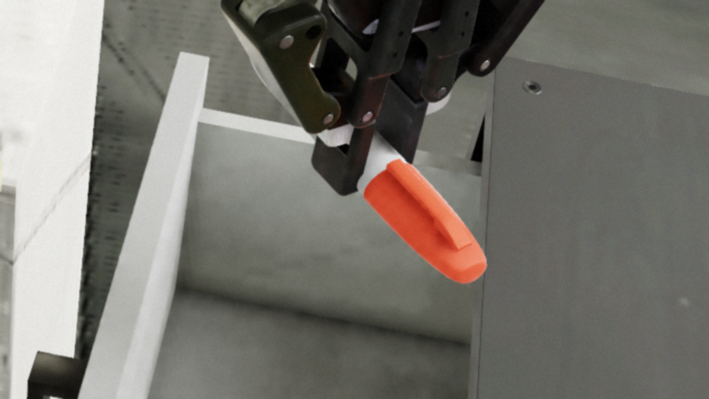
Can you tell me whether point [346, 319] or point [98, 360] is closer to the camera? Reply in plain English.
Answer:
Point [98, 360] is closest.
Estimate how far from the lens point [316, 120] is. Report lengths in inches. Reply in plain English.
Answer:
That's 20.6 in.
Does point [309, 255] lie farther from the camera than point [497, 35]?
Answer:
yes
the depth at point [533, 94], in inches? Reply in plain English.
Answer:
It's about 28.1 in away.
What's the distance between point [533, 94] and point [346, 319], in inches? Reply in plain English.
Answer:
Roughly 6.9 in.
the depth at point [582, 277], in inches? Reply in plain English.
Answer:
Somewhere near 25.1 in.
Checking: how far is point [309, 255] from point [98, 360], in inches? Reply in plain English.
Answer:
Straight line: 8.3 in.
